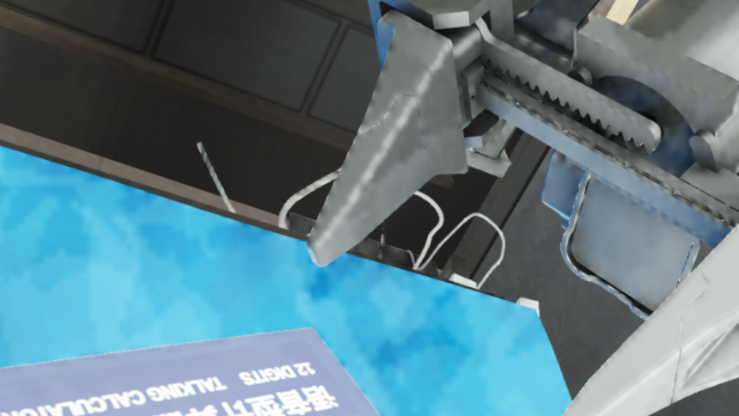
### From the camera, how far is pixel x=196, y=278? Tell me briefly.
Depth: 50.2 centimeters.

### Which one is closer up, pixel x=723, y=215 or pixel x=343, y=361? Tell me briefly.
Pixel x=723, y=215, I think.

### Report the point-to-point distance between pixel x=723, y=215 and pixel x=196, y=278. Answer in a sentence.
It comes to 30.8 centimeters.

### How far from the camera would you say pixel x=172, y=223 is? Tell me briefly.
About 53.6 centimeters.

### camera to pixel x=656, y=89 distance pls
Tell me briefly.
Estimated at 26.9 centimeters.

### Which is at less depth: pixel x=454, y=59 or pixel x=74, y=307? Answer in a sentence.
Pixel x=454, y=59 is closer to the camera.

